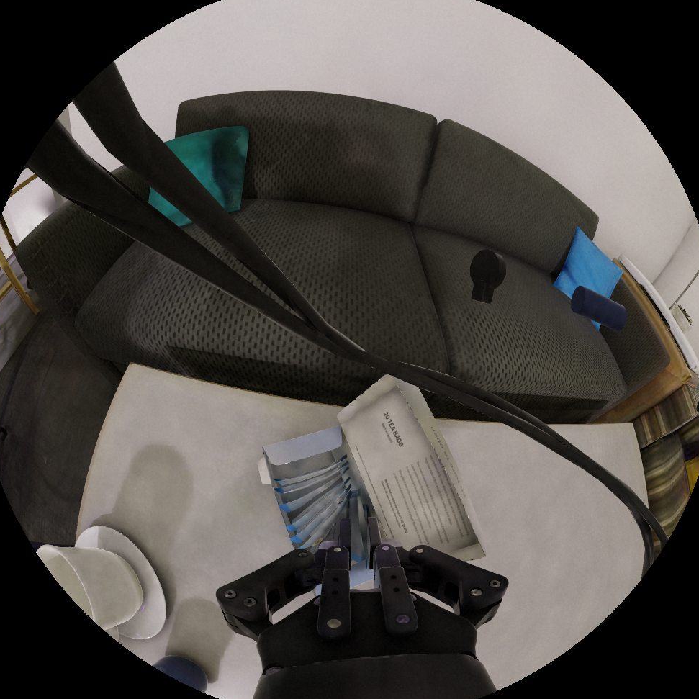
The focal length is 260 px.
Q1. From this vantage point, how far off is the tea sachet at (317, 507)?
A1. 16.4 centimeters, roughly.

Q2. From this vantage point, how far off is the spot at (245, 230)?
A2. 48.5 centimeters, roughly.

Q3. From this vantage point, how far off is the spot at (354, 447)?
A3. 19.2 centimeters, roughly.

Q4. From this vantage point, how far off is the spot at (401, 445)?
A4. 17.0 centimeters, roughly.

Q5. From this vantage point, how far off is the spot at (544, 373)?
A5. 41.7 centimeters, roughly.

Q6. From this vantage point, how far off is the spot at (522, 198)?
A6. 57.5 centimeters, roughly.

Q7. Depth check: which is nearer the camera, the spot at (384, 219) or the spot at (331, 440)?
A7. The spot at (331, 440) is nearer.

